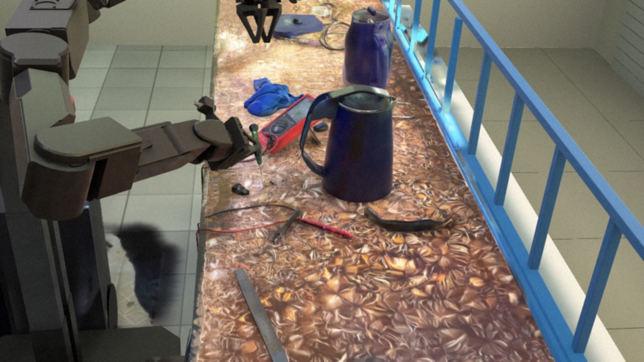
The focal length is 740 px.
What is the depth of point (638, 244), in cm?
98.7
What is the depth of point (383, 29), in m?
2.036
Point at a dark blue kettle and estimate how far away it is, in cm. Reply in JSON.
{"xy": [346, 166], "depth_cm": 160.1}
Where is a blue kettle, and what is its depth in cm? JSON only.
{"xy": [369, 33], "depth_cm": 203.0}
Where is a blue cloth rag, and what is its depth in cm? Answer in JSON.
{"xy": [261, 104], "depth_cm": 197.5}
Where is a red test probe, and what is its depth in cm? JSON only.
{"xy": [330, 229], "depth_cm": 153.0}
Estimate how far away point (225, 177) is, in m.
1.703
